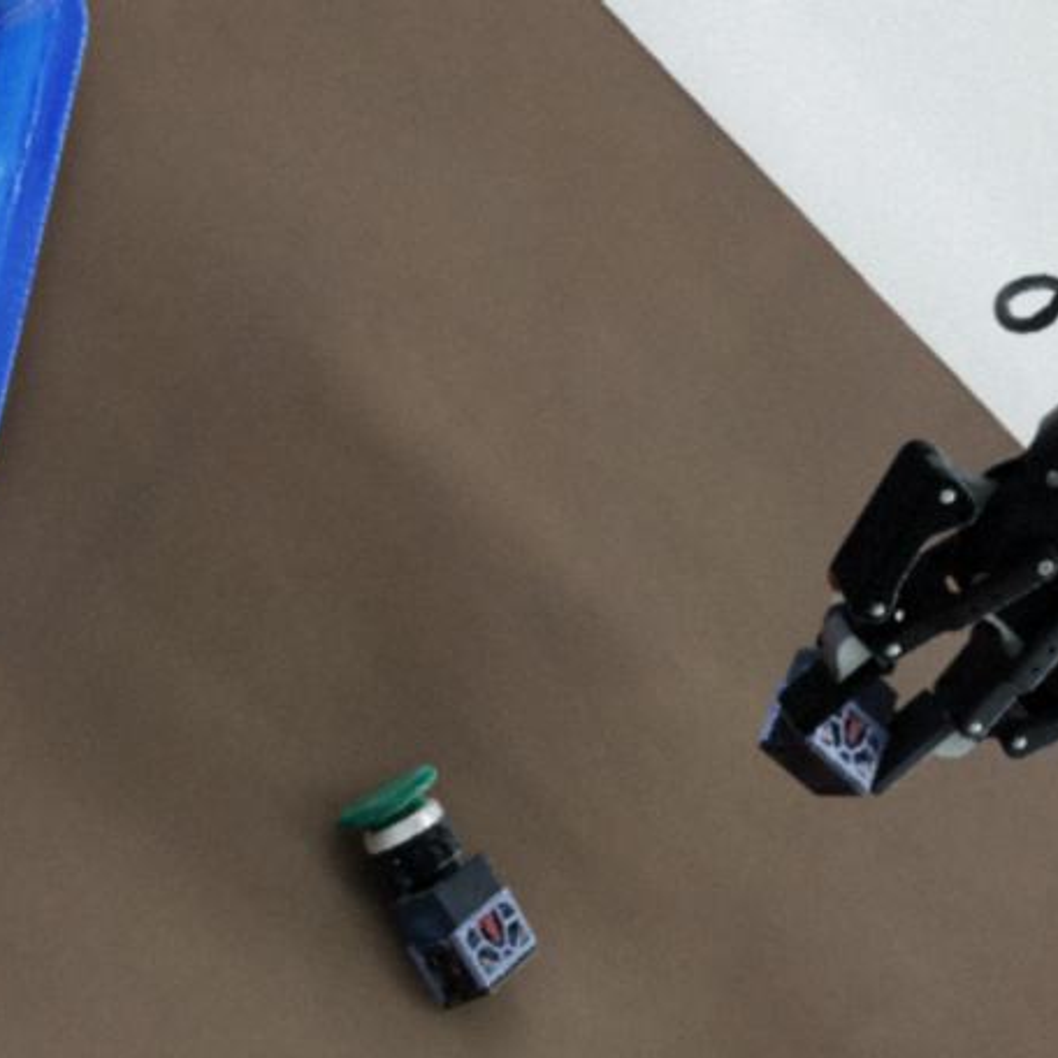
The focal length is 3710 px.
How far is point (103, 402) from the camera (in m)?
1.321
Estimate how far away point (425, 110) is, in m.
1.500
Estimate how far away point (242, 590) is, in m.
1.326
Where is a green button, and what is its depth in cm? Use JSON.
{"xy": [441, 910], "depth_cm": 128.7}
